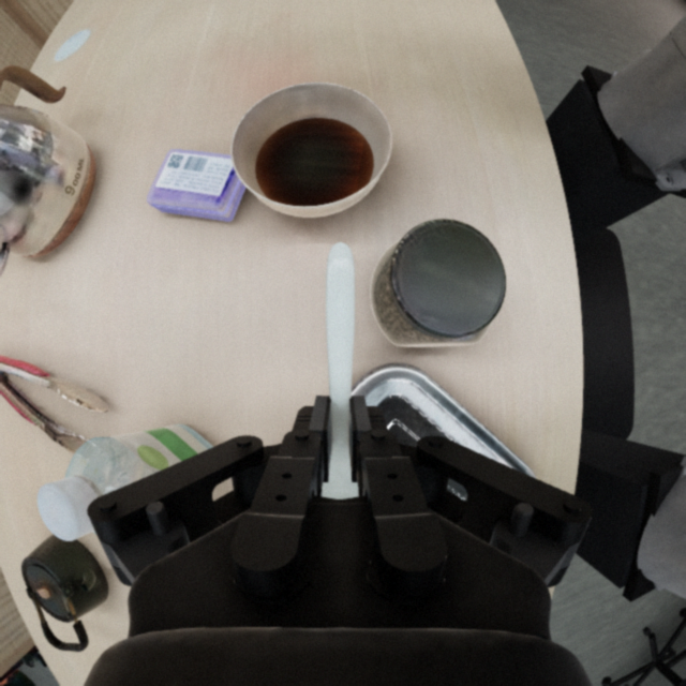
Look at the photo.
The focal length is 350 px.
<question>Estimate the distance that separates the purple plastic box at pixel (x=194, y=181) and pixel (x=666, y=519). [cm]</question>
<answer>Approximately 56.5 centimeters.</answer>
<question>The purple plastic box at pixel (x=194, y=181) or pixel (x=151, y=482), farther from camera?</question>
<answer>That's the purple plastic box at pixel (x=194, y=181).</answer>
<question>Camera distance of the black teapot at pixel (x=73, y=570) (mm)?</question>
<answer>Estimated at 223 millimeters.</answer>
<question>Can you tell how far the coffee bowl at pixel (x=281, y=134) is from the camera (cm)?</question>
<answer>That's 25.8 centimeters.</answer>
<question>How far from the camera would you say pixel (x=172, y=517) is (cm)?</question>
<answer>Close to 7.7 centimeters.</answer>
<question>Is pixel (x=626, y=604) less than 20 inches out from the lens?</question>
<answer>No.</answer>
